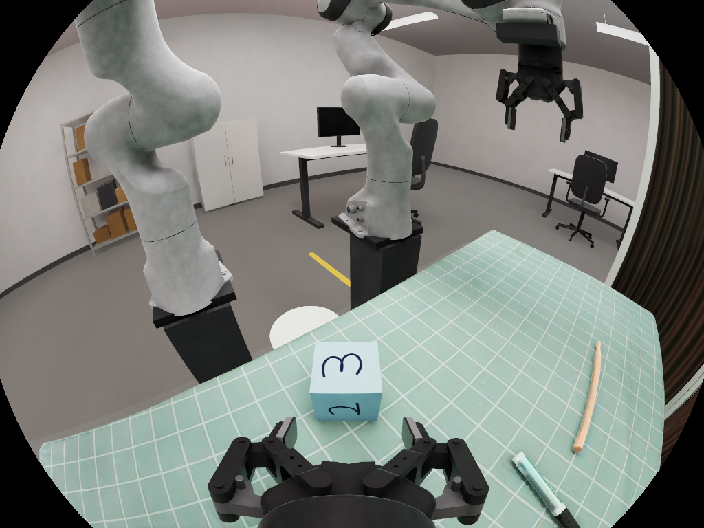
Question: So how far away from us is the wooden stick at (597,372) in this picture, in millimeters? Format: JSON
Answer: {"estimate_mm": 239}

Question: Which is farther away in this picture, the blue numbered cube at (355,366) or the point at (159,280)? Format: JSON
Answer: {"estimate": "point at (159,280)"}

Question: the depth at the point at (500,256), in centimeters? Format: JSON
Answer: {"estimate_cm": 57.4}

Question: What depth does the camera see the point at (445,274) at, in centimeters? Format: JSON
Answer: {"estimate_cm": 50.6}

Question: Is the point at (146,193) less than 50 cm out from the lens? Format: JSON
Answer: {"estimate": true}

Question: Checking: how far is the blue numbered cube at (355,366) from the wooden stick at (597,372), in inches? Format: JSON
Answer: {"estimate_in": 15.1}

